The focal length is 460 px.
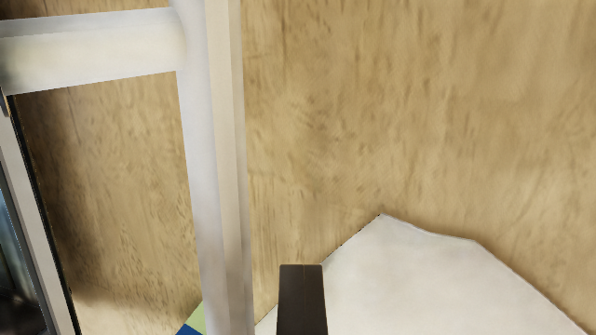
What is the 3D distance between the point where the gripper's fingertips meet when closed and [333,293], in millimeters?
101

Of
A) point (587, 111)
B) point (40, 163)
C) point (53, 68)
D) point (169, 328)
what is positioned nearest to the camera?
point (53, 68)

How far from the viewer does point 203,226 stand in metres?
0.109

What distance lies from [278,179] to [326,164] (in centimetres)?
2.6

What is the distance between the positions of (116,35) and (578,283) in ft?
0.627

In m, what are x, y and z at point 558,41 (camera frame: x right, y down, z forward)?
(0.085, -0.041, 0.152)

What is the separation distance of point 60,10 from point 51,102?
0.175 feet

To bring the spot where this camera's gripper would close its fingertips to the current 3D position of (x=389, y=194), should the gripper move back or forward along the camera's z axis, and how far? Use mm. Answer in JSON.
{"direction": "forward", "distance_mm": 63}

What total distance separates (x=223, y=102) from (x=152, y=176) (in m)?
0.178

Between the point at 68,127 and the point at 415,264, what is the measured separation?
0.195m

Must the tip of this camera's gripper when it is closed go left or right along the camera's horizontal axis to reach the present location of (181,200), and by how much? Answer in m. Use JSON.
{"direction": "left", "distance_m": 0.063}

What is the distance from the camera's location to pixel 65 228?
295 millimetres

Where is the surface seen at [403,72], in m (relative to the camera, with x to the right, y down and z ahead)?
(0.040, -0.036, 0.175)

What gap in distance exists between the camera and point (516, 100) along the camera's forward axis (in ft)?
0.541

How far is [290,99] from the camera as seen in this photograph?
19.7 cm

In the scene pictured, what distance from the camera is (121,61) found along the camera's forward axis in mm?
83

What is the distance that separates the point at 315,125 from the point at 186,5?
119 millimetres

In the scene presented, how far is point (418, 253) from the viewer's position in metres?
0.203

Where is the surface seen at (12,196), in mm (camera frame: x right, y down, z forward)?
(-47, 5, 77)

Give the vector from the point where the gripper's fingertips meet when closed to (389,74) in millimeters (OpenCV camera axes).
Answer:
(34, -72, 40)

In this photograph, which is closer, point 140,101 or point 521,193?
point 521,193

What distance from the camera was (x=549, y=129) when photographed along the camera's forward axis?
0.165 metres

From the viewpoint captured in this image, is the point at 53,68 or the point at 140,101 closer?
the point at 53,68

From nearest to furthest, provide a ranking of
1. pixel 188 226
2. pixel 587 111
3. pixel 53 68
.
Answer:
pixel 53 68, pixel 587 111, pixel 188 226

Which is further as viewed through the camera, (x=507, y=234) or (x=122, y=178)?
(x=122, y=178)

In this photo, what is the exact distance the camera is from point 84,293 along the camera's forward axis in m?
0.320

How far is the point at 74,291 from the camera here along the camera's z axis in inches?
12.71
